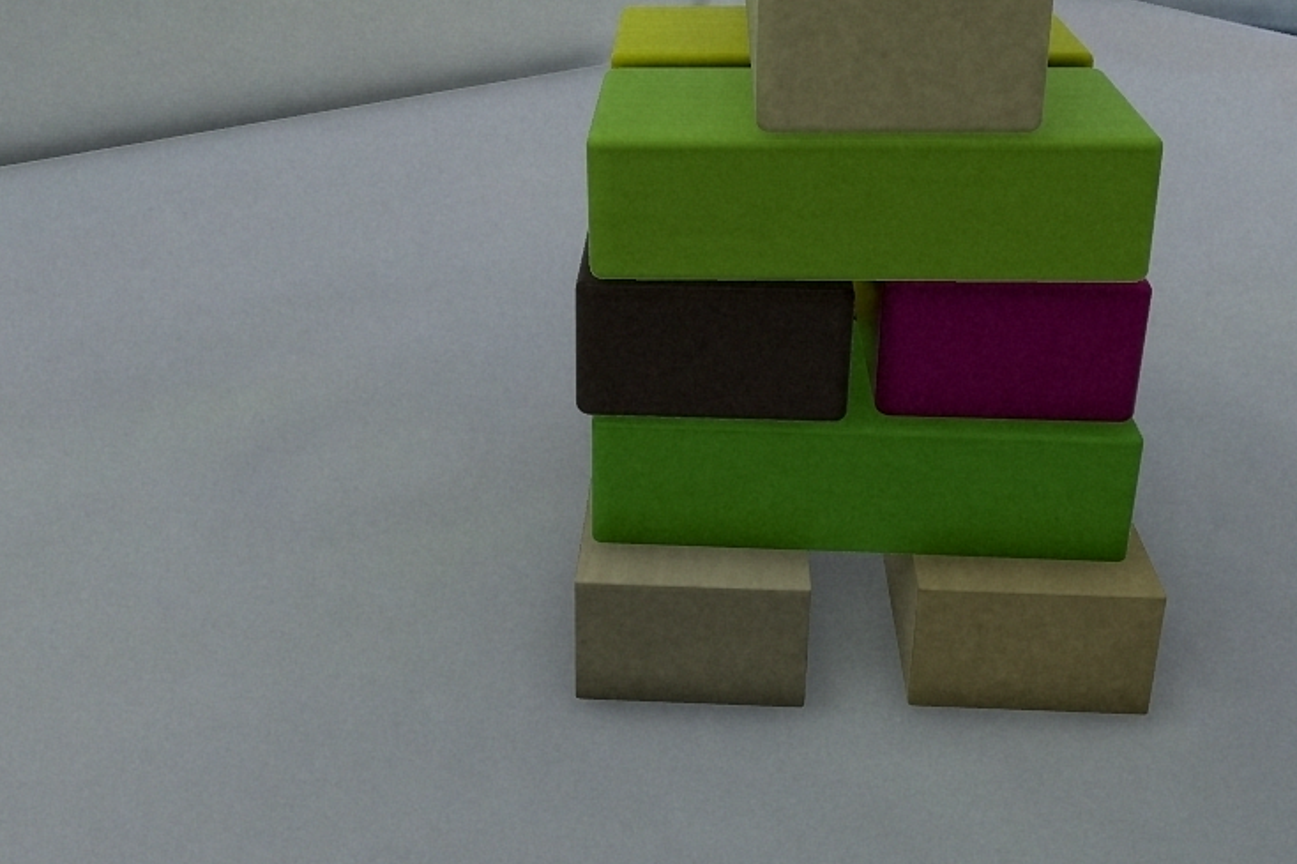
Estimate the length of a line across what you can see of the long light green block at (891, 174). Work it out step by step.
Physical span ≈ 5.5 cm
Edges: (586, 174), (1160, 174)
Apparent span = 1160 - 586 = 574 px
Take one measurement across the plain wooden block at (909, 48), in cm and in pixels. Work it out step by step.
Physical span ≈ 2.8 cm
Edges: (749, 38), (1047, 57)
Apparent span = sqrt((1047 - 749)^2 + (57 - 38)^2) = 299 px
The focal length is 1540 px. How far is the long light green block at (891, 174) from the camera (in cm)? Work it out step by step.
Depth = focal length * physical span / apparent span = 1540 * 5.5 / 574 = 14.8 cm
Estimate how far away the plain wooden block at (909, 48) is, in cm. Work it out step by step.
Depth = focal length * physical span / apparent span = 1540 * 2.8 / 299 = 14.4 cm
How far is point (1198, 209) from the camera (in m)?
0.31
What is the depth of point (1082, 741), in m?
0.16
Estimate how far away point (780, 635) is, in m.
0.16
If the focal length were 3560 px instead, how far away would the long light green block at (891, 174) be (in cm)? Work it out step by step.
Depth = focal length * physical span / apparent span = 3560 * 5.5 / 574 = 34.1 cm
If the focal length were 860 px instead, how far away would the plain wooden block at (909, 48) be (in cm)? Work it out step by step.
Depth = focal length * physical span / apparent span = 860 * 2.8 / 299 = 8.1 cm
